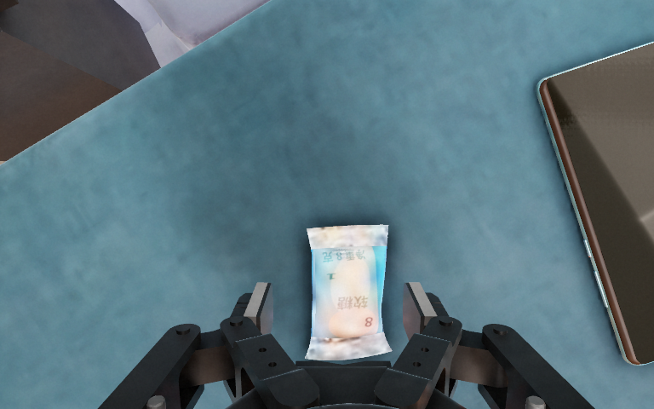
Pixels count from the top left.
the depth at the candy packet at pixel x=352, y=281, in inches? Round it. The camera is 9 inches from the candy packet at pixel x=352, y=281.
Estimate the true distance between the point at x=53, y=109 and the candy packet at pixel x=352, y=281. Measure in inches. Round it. Around 12 inches, point to point.
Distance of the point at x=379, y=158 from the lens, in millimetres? Roughly 251 millimetres from the viewpoint.
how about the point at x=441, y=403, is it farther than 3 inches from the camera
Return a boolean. true
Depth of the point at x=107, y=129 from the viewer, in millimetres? Its depth is about 250 millimetres.
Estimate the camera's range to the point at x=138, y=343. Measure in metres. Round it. About 0.25 metres from the camera.
